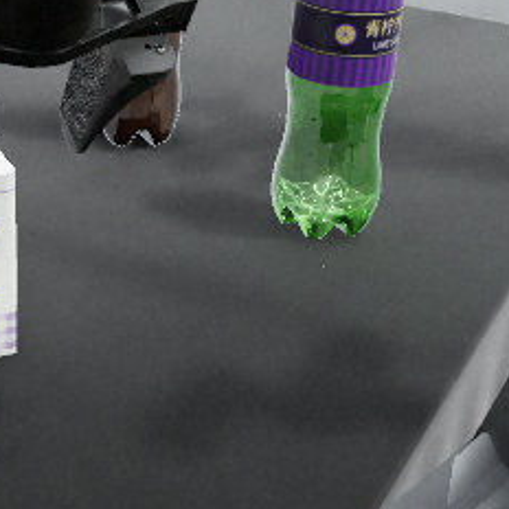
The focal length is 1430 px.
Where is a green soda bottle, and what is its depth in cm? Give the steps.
Position in the image: (321, 119)
Endpoints: (287, 52), (394, 65)
Apparent size = sqrt((394 - 287)^2 + (65 - 52)^2) = 108 px
Physical size ≈ 6.0 cm
Depth = focal length * physical size / apparent size = 1430 * 6.0 / 108 = 79.4 cm
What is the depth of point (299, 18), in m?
0.795
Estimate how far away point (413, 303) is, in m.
0.782
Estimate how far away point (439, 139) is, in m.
1.006
